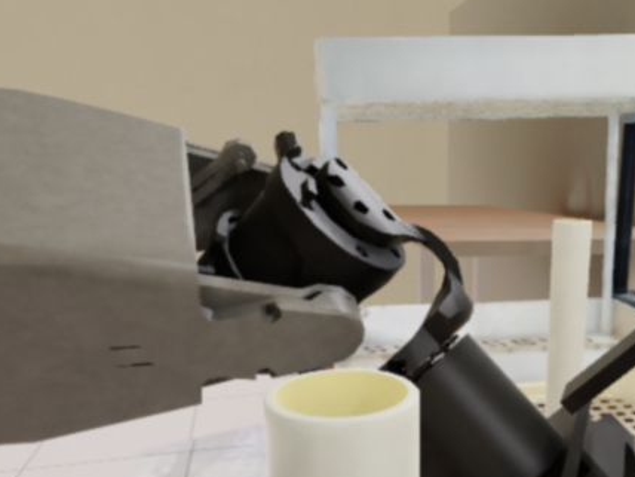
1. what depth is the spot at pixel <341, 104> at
55.6 centimeters
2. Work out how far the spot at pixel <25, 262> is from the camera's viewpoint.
17.9 centimeters
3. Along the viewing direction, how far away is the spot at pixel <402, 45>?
52.5 centimeters
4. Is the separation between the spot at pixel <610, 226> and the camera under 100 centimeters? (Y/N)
Y
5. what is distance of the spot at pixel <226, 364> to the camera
21.7 centimeters
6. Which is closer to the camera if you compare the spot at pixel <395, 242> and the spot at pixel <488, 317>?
the spot at pixel <395, 242>
